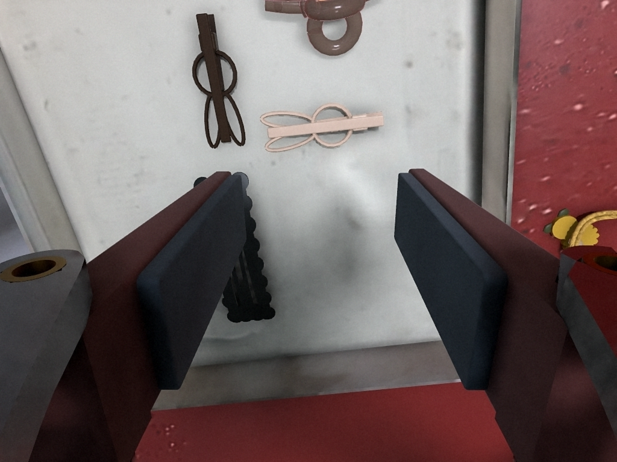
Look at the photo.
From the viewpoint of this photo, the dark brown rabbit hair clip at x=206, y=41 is 160 mm away.
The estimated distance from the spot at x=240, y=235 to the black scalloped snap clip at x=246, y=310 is 120 mm.
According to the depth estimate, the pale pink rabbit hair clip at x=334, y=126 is 173 mm from the camera.
